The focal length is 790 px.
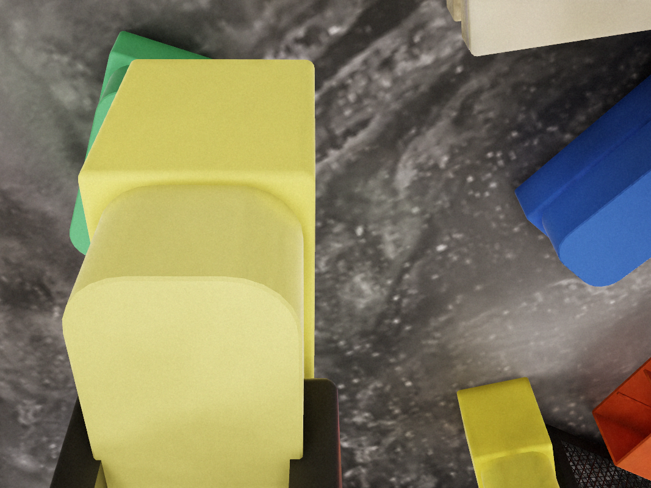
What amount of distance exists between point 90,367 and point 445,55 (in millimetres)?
193

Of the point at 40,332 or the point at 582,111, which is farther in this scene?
the point at 40,332

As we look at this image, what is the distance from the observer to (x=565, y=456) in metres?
0.348

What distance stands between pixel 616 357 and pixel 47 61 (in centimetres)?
25.6

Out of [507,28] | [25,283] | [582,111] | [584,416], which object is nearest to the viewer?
[507,28]

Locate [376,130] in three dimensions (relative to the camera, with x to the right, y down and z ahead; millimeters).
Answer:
(18, -39, 273)

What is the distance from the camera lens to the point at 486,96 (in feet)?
0.878

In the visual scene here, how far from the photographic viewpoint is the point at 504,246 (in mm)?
304

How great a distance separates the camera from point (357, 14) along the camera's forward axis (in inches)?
9.81

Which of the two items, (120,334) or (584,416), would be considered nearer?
(120,334)

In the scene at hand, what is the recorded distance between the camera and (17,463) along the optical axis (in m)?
0.362

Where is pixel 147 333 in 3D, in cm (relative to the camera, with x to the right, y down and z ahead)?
(-2.1, 1.1, 9.2)

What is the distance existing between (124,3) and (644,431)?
0.955 feet

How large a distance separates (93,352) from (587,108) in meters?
0.222

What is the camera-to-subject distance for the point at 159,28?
0.248 m

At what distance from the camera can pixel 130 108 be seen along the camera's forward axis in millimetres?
117

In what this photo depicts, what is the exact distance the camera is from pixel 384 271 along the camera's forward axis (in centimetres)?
30.8

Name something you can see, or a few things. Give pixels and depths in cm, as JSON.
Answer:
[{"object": "black mesh basket", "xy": [558, 447], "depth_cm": 35.1}]
